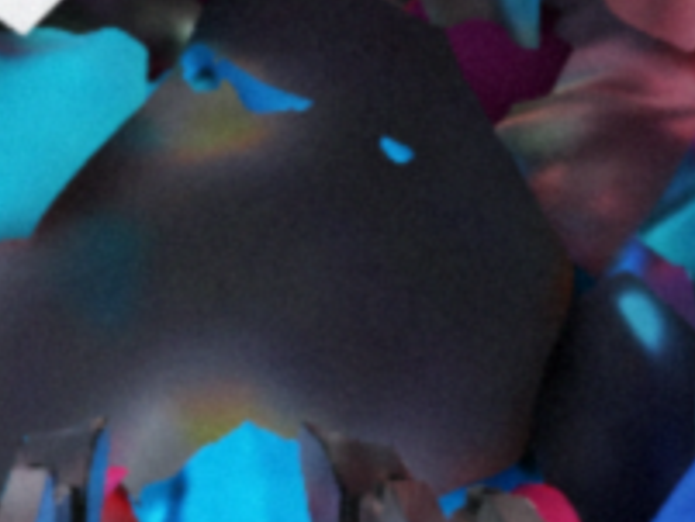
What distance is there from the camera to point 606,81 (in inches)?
17.01

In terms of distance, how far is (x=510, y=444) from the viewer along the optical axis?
0.327m

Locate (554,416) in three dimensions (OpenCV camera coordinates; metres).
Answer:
(0.057, 0.044, 0.343)

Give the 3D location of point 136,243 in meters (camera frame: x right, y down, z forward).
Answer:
(-0.064, -0.005, 0.342)

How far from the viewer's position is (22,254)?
1.084 ft

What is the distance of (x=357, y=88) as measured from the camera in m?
0.397

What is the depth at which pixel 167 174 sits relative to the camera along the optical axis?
0.364m

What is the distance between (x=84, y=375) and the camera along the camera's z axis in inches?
12.47

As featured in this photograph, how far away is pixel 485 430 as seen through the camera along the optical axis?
1.072ft

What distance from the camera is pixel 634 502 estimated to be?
13.54 inches

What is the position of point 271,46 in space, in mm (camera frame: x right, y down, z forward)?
(-28, -77, 415)

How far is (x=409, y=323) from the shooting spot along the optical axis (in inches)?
13.22
